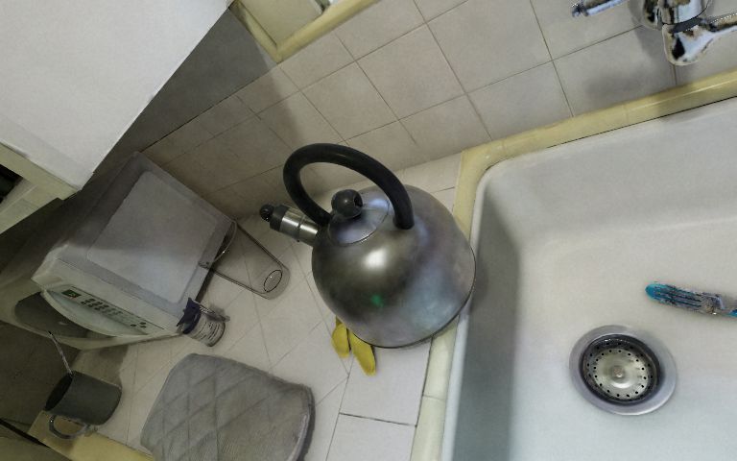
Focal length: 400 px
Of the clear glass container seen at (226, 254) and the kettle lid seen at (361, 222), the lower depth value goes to the kettle lid.
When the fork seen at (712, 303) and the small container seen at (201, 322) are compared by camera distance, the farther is the small container.
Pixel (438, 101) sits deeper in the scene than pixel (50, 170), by 23.0 cm.
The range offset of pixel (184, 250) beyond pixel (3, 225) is 27.9 cm.
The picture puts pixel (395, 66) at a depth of 52.6 cm.
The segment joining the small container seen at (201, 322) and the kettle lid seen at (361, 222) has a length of 42.6 cm.
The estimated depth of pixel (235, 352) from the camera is 66.6 cm.
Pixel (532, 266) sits 62.6 cm from the camera.
